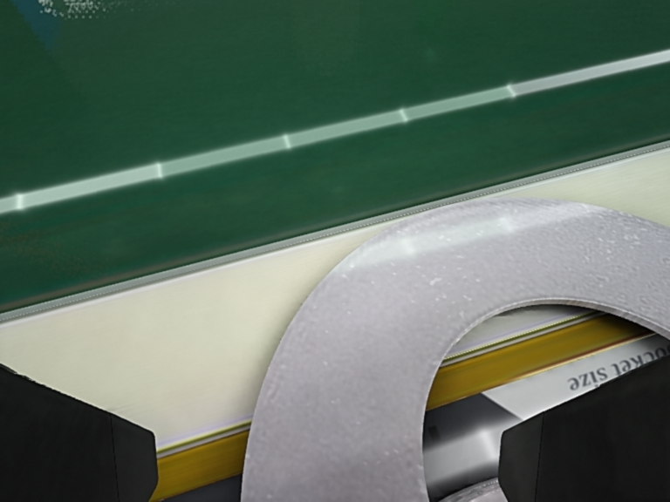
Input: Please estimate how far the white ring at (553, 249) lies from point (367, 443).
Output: 9.8 cm
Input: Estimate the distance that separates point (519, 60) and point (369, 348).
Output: 18.6 cm
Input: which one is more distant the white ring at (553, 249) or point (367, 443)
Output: the white ring at (553, 249)
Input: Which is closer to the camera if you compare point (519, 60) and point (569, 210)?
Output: point (569, 210)
